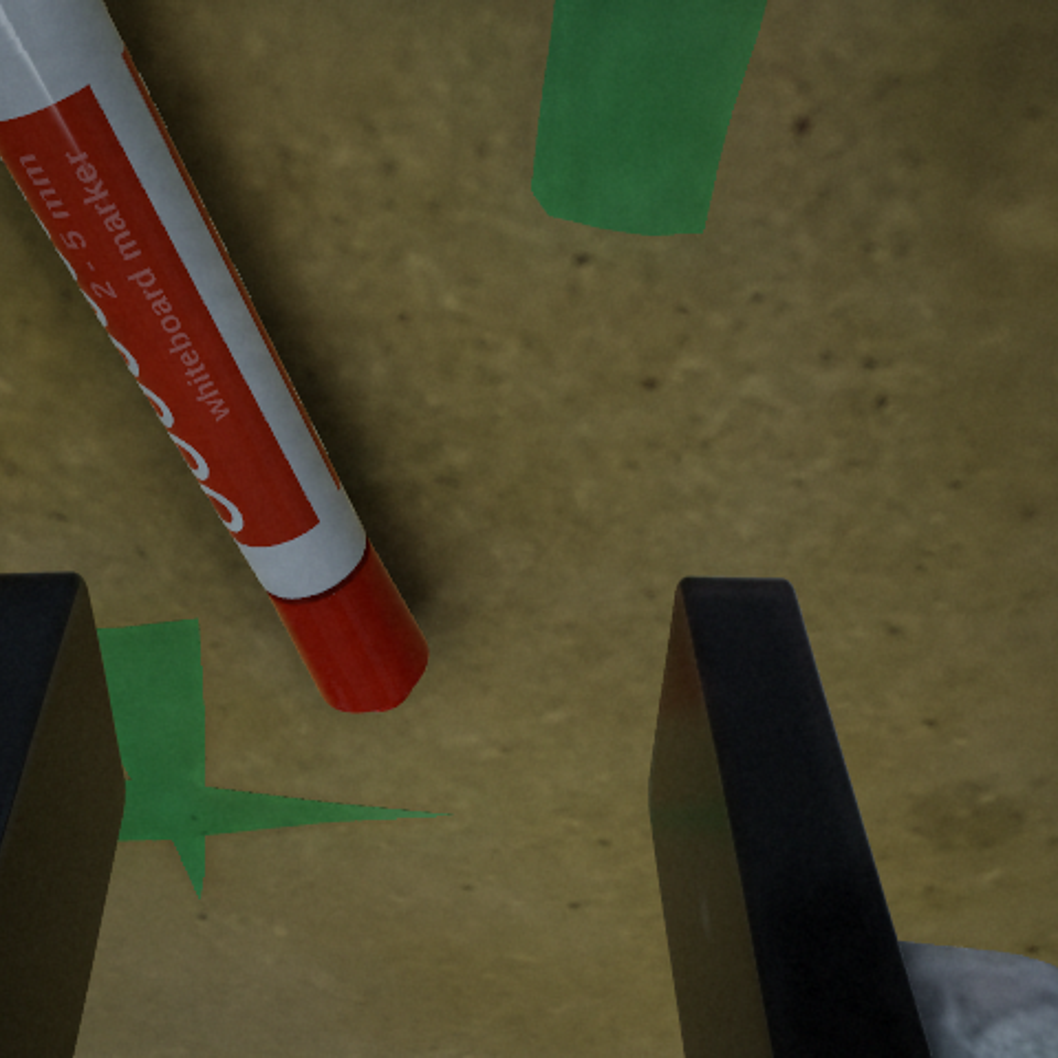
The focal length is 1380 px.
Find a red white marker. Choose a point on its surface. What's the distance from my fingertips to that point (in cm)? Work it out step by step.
Where the fingertips would meet: at (380, 672), depth ≈ 9.4 cm
Red white marker: at (51, 128), depth ≈ 14.5 cm
Ahead = object depth - fingertip depth = 14.5 - 9.4 = 5.1 cm
Right of the fingertips ≈ -3.7 cm
Down from the fingertips ≈ -5.2 cm
Distance = √(ahead² + right² + down²) = √(5.1² + (-3.7)² + (-5.2)²) = 8.2 cm
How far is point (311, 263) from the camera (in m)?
0.176
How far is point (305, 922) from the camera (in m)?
0.277
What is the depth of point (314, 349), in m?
0.185
